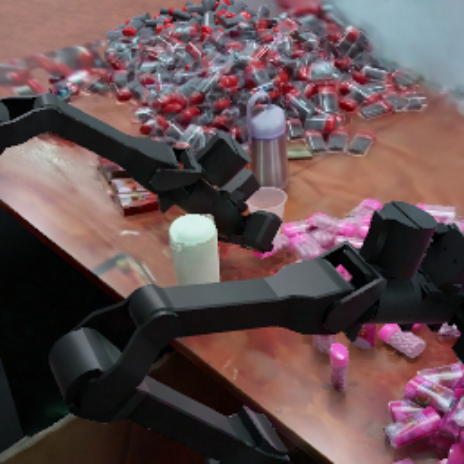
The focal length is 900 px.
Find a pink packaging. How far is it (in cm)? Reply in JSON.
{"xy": [416, 419], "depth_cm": 115.0}
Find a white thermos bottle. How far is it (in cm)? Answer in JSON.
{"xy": [196, 252], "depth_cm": 126.8}
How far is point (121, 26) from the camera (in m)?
2.29
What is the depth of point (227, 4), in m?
2.27
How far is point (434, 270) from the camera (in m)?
0.96
